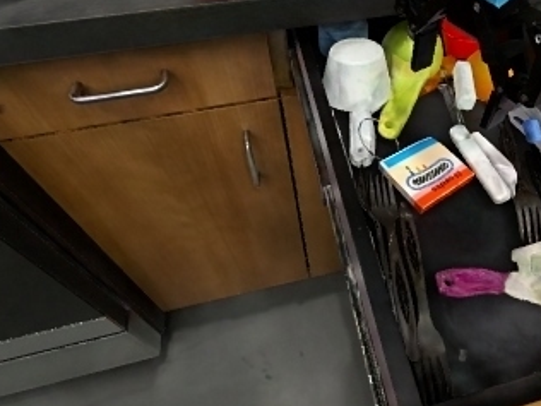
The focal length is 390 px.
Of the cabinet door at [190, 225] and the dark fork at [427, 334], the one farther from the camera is the cabinet door.
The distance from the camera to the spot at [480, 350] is 30cm.
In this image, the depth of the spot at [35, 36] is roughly 40cm.
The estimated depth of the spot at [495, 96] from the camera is 24cm.
